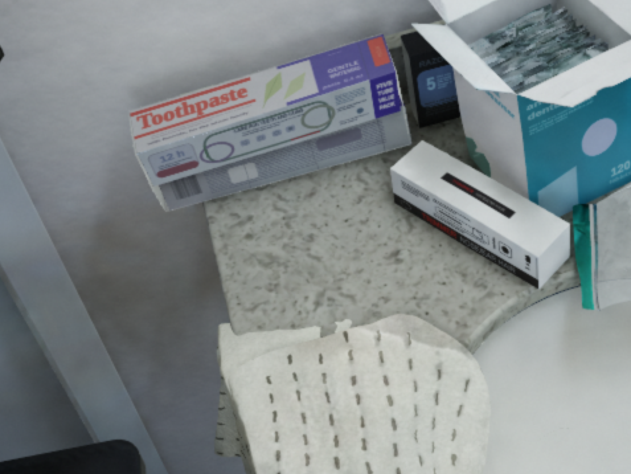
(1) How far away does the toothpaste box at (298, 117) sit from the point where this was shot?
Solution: The toothpaste box at (298, 117) sits about 104.4 centimeters away.
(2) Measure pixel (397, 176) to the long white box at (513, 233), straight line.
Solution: Somewhere around 11.7 centimeters.
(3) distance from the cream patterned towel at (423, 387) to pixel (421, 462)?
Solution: It's about 6.5 centimeters.
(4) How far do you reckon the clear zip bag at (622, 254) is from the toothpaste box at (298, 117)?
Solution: 28.5 centimeters or so.
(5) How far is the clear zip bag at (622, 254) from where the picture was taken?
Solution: Close to 98.6 centimeters.
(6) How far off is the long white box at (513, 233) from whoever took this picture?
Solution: 97.6 centimeters, roughly.
